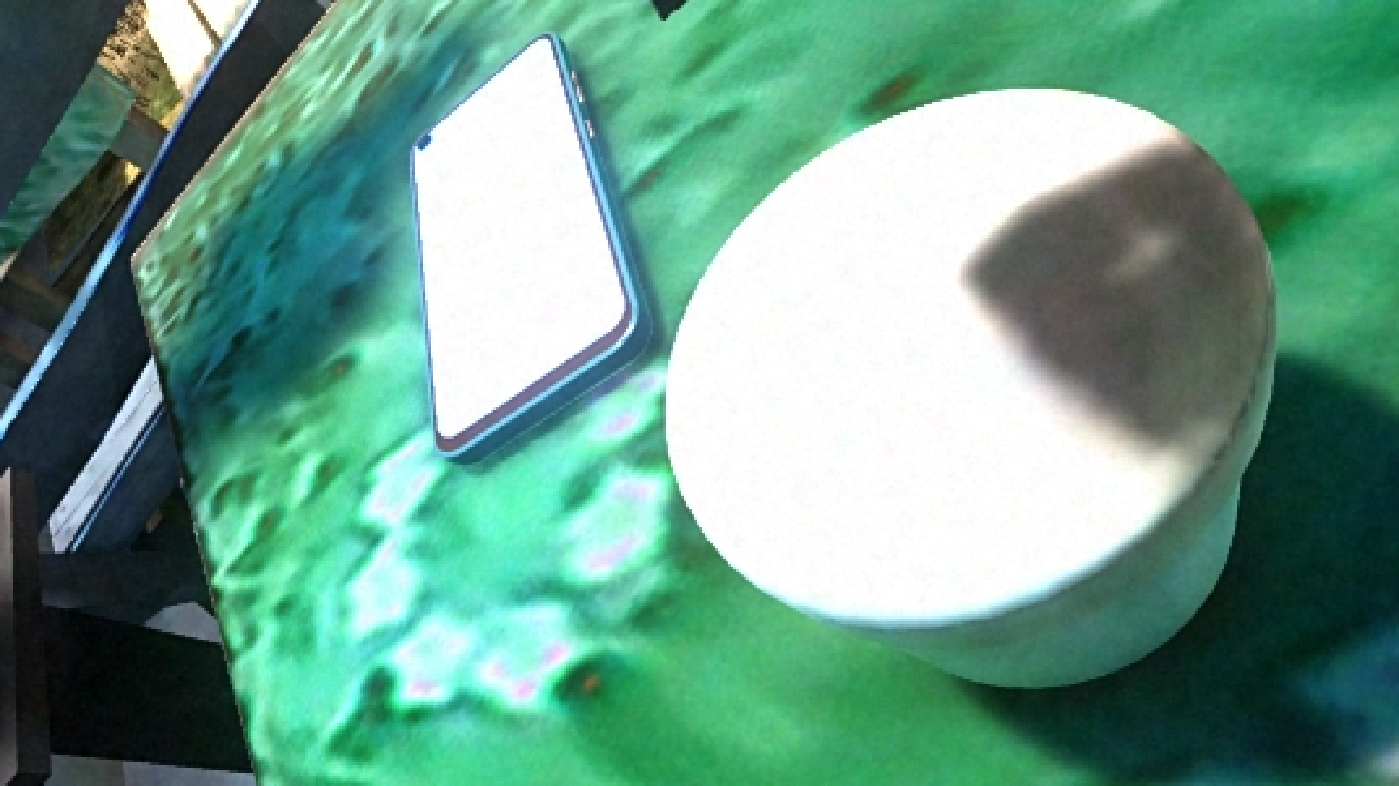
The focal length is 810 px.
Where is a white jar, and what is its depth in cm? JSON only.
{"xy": [1092, 285], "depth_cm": 8.9}
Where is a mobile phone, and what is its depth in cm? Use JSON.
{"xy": [481, 210], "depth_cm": 27.8}
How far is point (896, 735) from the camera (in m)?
0.15
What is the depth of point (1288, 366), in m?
0.14
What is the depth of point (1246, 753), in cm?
12.1
